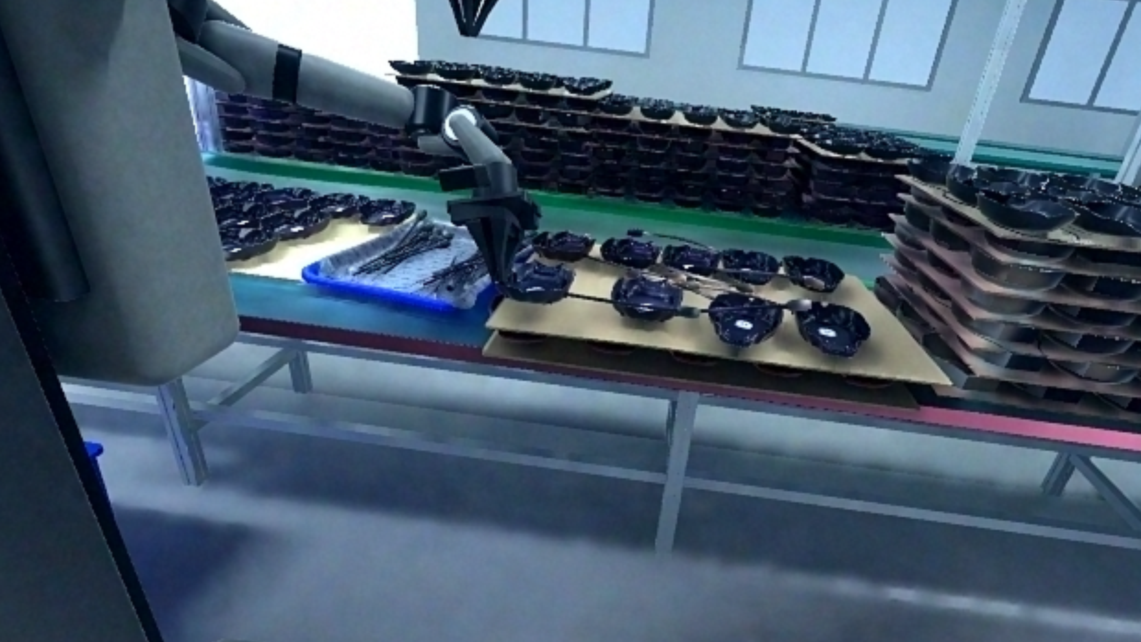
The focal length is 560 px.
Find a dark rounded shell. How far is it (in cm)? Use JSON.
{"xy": [830, 339], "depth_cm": 72.3}
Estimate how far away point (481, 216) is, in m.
0.67
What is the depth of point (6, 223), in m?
0.32
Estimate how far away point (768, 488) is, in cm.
132.0
